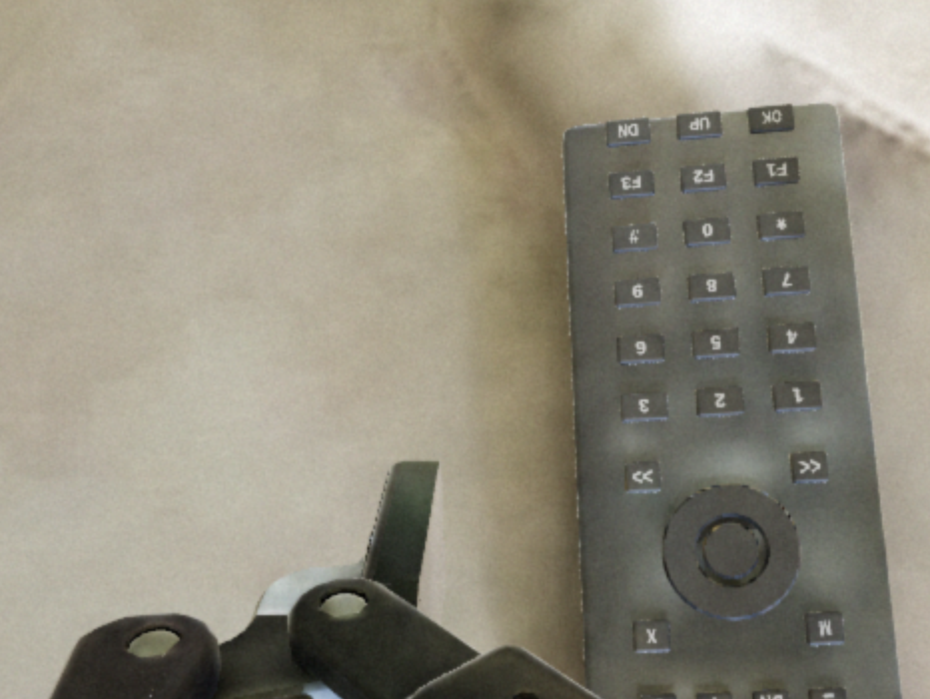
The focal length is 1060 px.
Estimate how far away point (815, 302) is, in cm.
19.8
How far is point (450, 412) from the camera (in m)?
0.230
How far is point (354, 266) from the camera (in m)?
0.240
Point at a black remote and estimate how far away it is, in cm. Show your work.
Location: (753, 426)
Edge pixels: (574, 440), (871, 409)
Size in the image = √((871 − 574)² + (440 − 409)²) = 299 px
Real size ≈ 5.4 cm
Depth = focal length × real size / size in the image = 1060 × 5.4 / 299 = 19.1 cm
